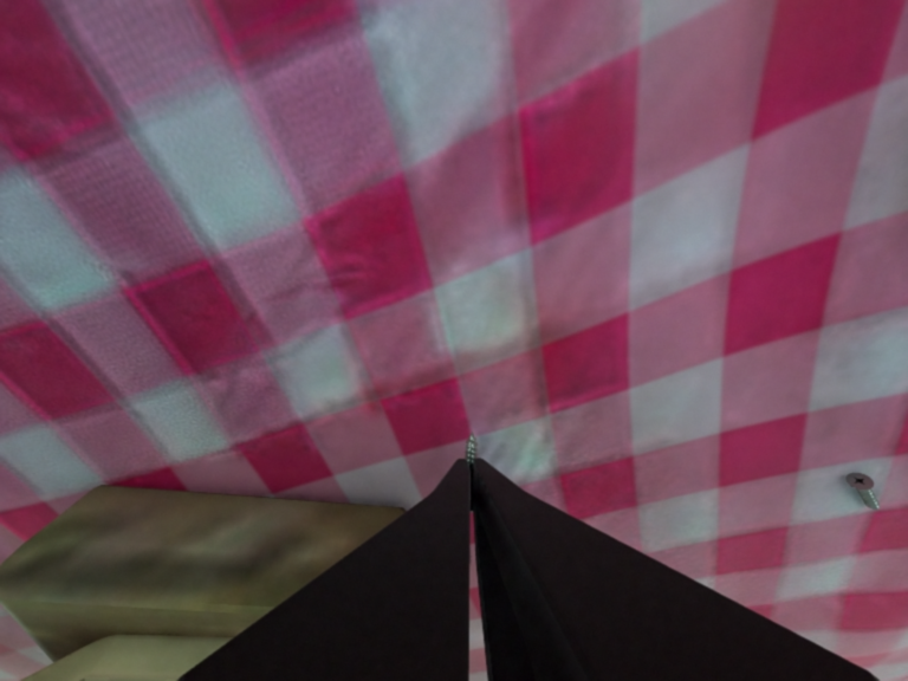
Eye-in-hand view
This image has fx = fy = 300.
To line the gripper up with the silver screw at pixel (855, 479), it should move 151 mm right and 16 mm down.
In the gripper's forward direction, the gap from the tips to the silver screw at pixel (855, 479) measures 22 mm.
